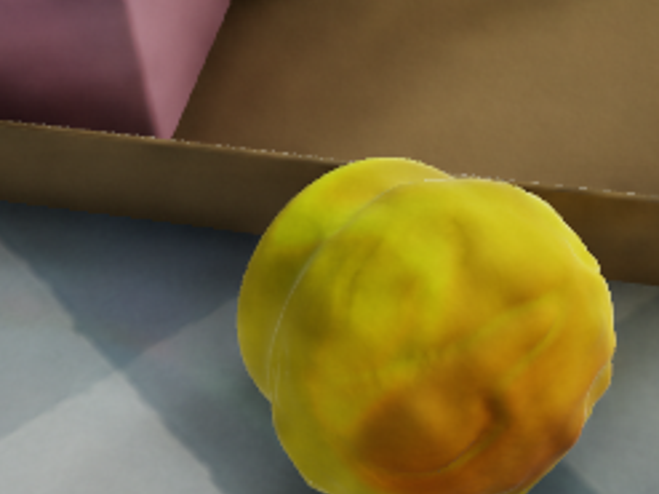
Range to the pink block at (x=84, y=9)? Use centimetres. Tell me briefly. -> Close to 55.7 cm.
please estimate depth for point (x=225, y=260)
Use centimetres. Answer in a sentence. -> I'd say 57.2 cm.
Can you tell how far point (x=140, y=359) is from the camera? Use centimetres. Answer in a sentence. -> It's 55.8 cm away.
How far away from the viewer does point (x=542, y=1) sit? Use centimetres. Tell me briefly. -> Maybe 60.5 cm.
How far away does point (x=97, y=198) sit from the point where this was shot? Use centimetres. Answer in a sentence. -> The camera is 58.0 cm from point (x=97, y=198).
Give me the direct distance from point (x=134, y=492) to the pink block at (x=84, y=9). Use centimetres. Tell me briefly. -> Around 9.6 cm, point to point.
Compare the depth of point (x=460, y=481) and point (x=366, y=105); which is closer to the camera? Tell me briefly. -> Point (x=460, y=481), by the look of it.
From the camera, how far is point (x=134, y=492)? Use centimetres. Tell me briefly. -> About 53.6 cm.
